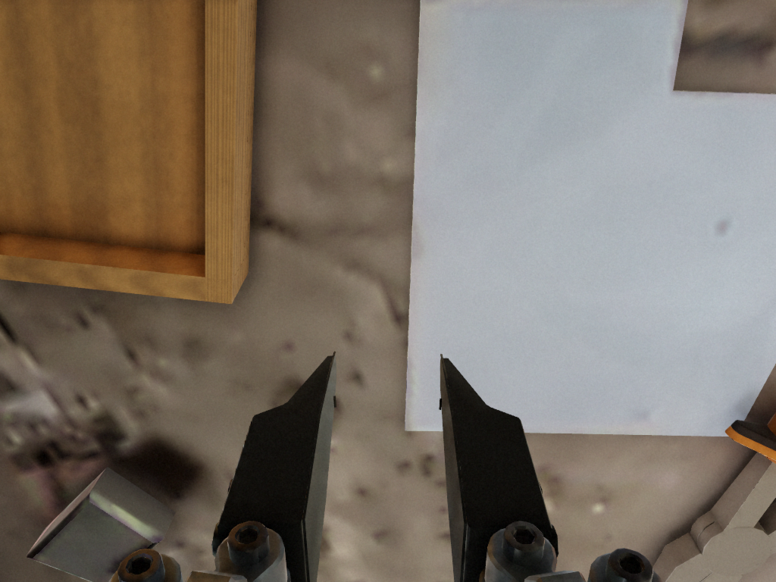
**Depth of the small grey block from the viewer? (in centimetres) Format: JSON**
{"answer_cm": 23.6}

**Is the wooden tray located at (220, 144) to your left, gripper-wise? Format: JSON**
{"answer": true}

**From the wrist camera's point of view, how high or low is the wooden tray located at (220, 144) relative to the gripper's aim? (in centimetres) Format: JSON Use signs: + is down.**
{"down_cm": -4.5}

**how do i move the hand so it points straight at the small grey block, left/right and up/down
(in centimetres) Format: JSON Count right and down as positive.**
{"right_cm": -11.0, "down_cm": 11.0}

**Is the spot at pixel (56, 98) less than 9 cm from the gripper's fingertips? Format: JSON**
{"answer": false}

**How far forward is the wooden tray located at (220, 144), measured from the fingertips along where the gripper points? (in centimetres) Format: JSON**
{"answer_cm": 4.0}

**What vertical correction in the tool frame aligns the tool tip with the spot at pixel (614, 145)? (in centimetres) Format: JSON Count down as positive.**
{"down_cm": -4.0}

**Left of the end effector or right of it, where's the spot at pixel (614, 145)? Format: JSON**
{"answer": "right"}

